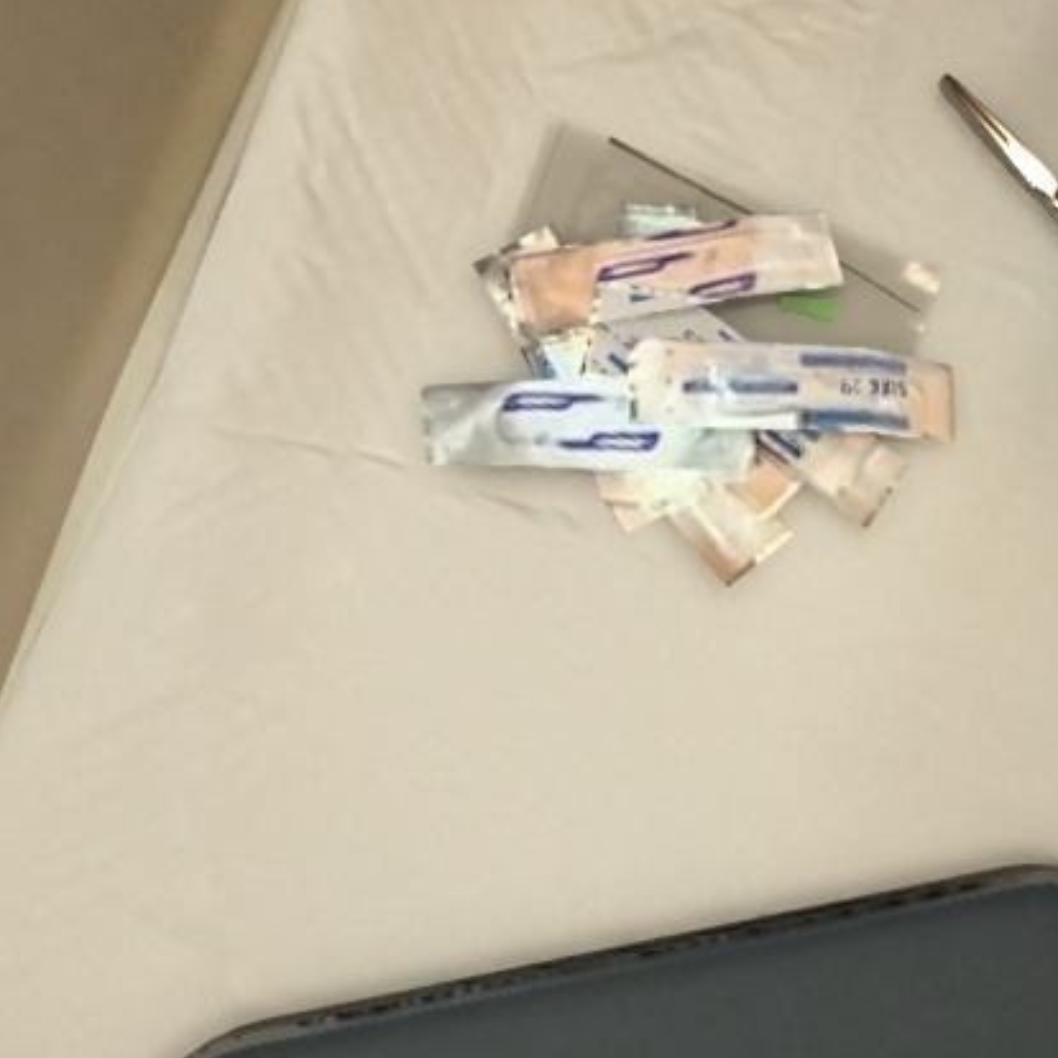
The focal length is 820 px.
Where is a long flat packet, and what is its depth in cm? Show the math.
Pixel: (474, 415)
Endpoints: (422, 418), (756, 432)
Size in pixels = sqrt((756 - 422)^2 + (432 - 418)^2) = 334 px
Real size: about 9.3 cm
Distance = focal length * real size / size in pixels = 820 * 9.3 / 334 = 22.8 cm
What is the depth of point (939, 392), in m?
0.230
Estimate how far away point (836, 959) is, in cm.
20.4
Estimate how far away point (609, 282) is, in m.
0.226
